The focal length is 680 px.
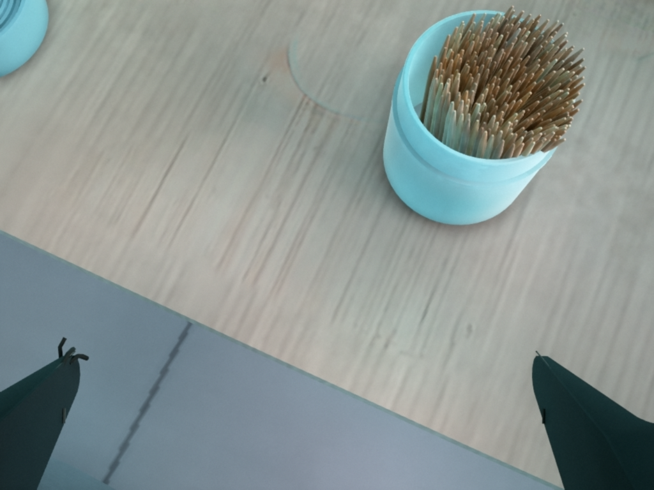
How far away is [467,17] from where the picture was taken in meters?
0.199

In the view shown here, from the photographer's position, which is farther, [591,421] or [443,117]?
[443,117]

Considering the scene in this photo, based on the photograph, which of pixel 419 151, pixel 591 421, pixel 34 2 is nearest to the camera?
pixel 591 421

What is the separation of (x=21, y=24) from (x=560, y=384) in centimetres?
21.8

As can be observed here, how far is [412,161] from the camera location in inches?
8.00

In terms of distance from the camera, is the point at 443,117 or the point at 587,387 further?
the point at 443,117

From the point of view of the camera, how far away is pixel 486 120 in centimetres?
18.4

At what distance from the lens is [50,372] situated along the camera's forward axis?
4.56 inches

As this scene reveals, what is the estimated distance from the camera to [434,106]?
19.0 centimetres

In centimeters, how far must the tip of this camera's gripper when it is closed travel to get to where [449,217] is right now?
10.8

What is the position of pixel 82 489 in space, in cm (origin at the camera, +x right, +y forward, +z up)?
(-13.0, 36.1, -13.0)

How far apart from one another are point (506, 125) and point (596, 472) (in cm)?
10.4

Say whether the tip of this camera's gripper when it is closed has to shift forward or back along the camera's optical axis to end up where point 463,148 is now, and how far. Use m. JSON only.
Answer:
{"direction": "forward", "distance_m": 0.057}

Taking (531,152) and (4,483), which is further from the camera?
(531,152)

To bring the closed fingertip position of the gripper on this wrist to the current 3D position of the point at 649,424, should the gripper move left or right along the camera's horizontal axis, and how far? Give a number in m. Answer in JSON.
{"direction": "right", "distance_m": 0.050}

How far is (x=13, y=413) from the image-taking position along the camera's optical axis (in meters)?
0.101

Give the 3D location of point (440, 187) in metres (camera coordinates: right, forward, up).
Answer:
(0.034, 0.205, 0.017)

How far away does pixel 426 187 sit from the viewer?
21.1cm

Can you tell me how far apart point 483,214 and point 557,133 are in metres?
0.050

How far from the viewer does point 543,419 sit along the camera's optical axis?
0.391ft

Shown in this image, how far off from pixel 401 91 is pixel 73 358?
4.59 inches

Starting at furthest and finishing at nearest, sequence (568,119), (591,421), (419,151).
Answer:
(419,151), (568,119), (591,421)

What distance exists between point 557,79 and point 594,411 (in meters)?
0.114

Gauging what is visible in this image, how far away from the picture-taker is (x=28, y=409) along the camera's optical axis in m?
0.106

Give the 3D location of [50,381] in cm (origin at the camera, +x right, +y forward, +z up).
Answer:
(-4.7, 11.5, -2.3)

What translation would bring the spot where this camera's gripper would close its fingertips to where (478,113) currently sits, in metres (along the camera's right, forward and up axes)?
(0.044, 0.046, 0.055)

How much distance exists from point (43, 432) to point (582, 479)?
0.280 feet
